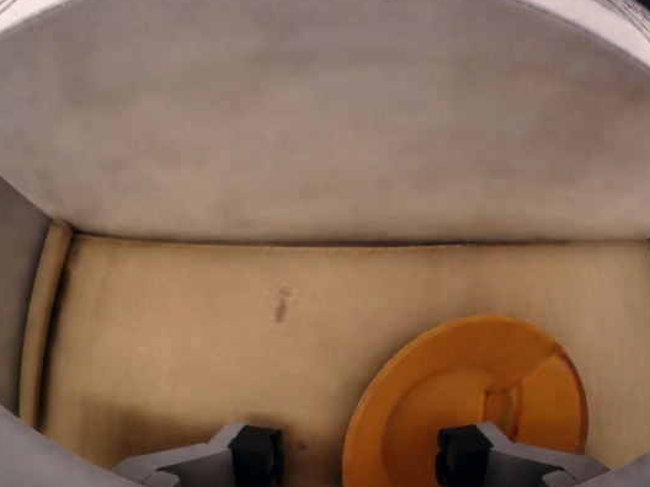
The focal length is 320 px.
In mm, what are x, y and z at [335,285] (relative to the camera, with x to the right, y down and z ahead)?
(4, 15, 114)

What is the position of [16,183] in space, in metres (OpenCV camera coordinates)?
(-0.117, -0.020, 0.078)

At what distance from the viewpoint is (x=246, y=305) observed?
0.364ft

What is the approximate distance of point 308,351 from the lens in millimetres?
104

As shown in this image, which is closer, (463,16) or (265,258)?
(463,16)

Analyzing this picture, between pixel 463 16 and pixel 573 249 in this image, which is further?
pixel 573 249

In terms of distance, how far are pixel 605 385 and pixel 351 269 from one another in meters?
0.131

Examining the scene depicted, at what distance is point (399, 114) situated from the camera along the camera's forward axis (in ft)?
0.193

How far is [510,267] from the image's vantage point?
0.116 m

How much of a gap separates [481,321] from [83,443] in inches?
5.92

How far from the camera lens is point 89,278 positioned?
0.367ft

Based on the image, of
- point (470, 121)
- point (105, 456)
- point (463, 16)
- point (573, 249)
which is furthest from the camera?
point (573, 249)

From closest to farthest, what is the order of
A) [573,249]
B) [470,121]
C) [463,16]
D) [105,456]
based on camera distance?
[463,16] < [470,121] < [105,456] < [573,249]

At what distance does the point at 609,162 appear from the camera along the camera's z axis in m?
0.064

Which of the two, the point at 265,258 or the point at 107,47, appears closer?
the point at 107,47

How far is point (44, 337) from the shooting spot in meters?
0.090

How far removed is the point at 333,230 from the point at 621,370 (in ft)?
0.502

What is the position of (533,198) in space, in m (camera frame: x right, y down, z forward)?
(0.068, -0.014, 0.087)

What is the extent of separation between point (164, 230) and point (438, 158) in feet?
0.339

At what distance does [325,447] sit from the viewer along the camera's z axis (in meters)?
0.089

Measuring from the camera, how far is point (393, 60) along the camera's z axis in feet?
0.152

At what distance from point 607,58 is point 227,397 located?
0.138m

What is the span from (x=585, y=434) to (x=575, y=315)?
0.060m
